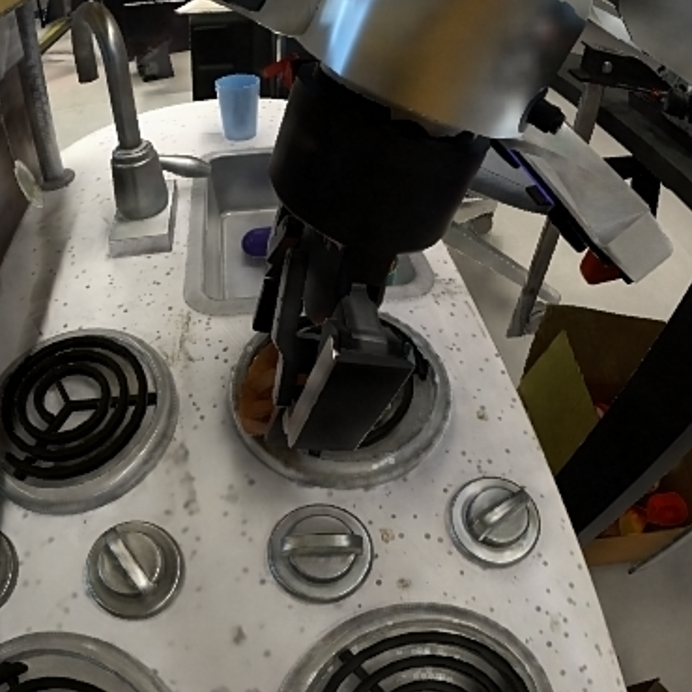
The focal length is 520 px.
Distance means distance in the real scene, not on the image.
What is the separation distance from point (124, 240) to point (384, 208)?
288 mm

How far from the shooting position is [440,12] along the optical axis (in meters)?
0.11

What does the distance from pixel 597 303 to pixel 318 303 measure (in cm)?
125.8

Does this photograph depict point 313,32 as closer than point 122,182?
Yes

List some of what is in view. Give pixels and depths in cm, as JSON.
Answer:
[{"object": "faucet", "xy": [103, 21], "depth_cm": 28.9}, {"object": "stove knob", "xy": [504, 515], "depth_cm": 24.4}, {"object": "hob knob", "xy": [126, 556], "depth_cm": 21.5}, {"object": "blue cup", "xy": [245, 103], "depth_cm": 49.7}]

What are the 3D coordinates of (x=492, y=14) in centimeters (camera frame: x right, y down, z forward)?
(3.9, -8.6, 11.2)

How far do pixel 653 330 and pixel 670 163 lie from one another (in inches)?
27.73

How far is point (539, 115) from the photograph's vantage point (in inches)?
5.61

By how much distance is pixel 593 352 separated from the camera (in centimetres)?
85.6

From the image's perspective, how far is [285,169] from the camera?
170 millimetres

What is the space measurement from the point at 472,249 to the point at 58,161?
875 mm

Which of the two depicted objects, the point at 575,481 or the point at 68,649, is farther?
the point at 575,481

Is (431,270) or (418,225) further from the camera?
(431,270)

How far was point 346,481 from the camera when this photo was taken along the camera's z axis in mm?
266

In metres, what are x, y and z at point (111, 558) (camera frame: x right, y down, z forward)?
(-0.114, 0.104, 0.221)

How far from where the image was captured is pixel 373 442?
276 mm

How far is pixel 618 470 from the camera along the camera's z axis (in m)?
0.46

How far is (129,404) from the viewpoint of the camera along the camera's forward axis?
286 millimetres
